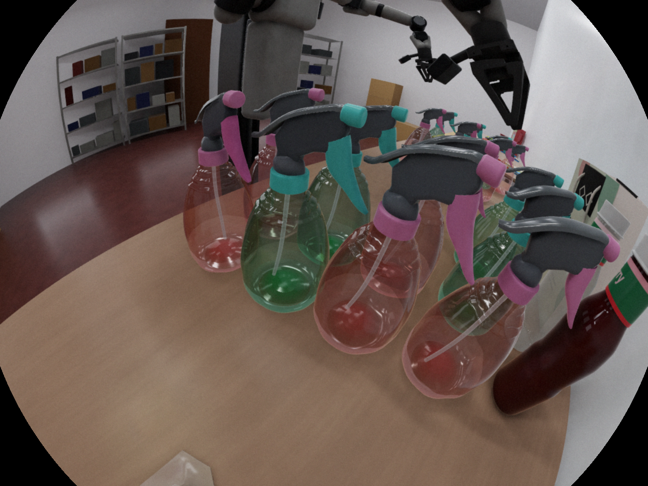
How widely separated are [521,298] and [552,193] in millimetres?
113

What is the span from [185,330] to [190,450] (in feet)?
0.381

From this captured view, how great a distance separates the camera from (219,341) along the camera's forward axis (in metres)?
0.196

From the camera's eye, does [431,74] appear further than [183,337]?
Yes

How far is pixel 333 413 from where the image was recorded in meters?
0.162

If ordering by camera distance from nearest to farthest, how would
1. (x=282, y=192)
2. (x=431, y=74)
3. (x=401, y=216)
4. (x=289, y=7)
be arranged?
(x=401, y=216) → (x=282, y=192) → (x=431, y=74) → (x=289, y=7)

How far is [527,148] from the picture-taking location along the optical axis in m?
0.531

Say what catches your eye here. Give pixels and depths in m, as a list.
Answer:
- green spray bottle (273, 233): 0.176 m
- dark red sauce bottle (520, 393): 0.136 m
- pink spray bottle (363, 309): 0.160 m

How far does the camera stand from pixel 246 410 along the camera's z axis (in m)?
0.153

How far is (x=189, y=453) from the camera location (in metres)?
0.112

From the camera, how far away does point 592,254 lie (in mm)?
75

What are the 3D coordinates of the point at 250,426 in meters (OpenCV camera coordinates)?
(-0.058, 0.144, 0.143)

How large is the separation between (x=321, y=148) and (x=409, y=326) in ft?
0.661

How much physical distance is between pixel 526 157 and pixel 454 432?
1.882m

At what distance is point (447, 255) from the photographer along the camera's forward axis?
34.3cm

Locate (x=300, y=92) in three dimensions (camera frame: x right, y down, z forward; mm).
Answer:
(-24, -154, 210)

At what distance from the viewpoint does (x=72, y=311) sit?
16.3 centimetres

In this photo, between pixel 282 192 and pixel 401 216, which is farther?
pixel 282 192
